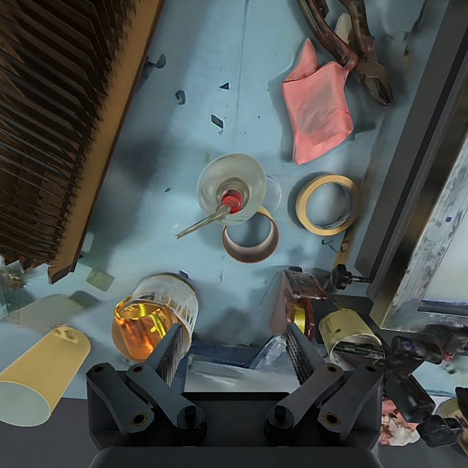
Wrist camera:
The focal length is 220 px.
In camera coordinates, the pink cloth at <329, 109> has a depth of 11.5 inches.
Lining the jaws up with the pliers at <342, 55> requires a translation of 5.5 inches right and 12.1 inches up.
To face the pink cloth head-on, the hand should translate 5.0 inches right and 9.5 inches up.
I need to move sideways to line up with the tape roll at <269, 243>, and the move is 2.4 inches right.
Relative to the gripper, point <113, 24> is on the left.
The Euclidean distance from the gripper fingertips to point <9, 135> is 12.9 inches.
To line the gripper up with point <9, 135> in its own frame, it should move 10.1 inches left and 7.5 inches up.
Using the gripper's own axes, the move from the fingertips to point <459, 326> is 12.7 inches right, 2.3 inches down and 4.9 inches forward.
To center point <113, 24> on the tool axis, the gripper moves 5.2 inches left and 12.0 inches up.
